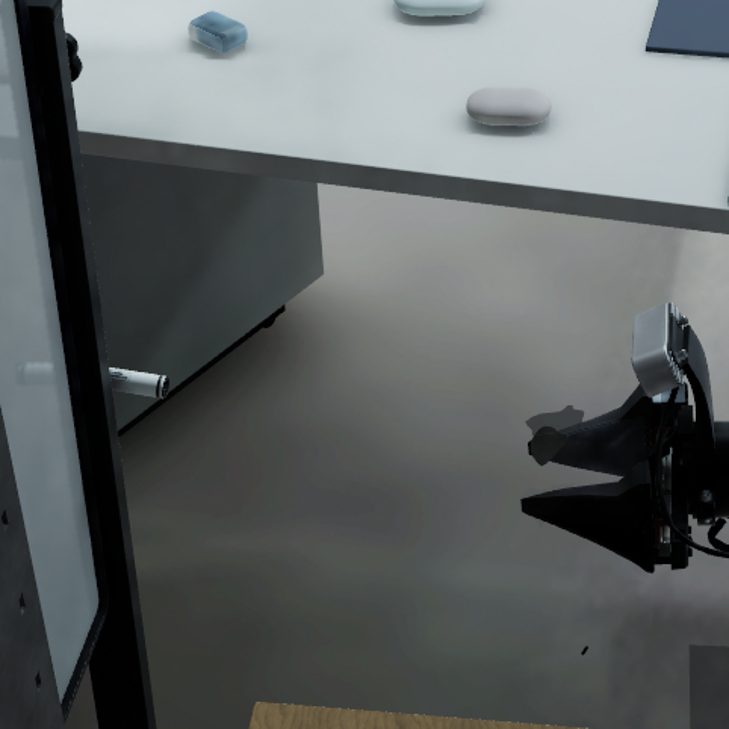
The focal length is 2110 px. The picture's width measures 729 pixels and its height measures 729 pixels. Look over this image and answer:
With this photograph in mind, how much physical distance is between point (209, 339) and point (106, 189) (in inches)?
13.37

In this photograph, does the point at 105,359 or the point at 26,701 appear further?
the point at 105,359

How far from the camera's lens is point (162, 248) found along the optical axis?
2.62 meters

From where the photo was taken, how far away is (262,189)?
274.3 centimetres

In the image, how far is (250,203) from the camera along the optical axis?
2732 millimetres

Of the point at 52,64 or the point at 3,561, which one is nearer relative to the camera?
the point at 3,561

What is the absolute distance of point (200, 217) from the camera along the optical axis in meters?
2.66

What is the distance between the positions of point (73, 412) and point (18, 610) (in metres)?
0.23

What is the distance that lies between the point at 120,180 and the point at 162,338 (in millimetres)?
258

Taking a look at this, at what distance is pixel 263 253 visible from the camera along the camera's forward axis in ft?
9.17

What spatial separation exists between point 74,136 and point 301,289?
1583mm

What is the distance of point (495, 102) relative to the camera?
1.84 m

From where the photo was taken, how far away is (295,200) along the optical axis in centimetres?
281.2

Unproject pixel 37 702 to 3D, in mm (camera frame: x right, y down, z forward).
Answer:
(-197, 203, 1267)

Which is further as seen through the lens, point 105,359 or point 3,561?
point 105,359

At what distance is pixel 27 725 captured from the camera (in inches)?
49.31

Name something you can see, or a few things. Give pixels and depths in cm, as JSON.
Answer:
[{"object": "grey mouse", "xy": [492, 105], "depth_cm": 184.2}, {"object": "small blue block", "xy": [235, 35], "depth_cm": 197.3}, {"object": "marker pen", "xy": [161, 390], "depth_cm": 144.8}]

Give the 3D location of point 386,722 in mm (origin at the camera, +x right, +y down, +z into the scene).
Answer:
(14, 235, 1388)
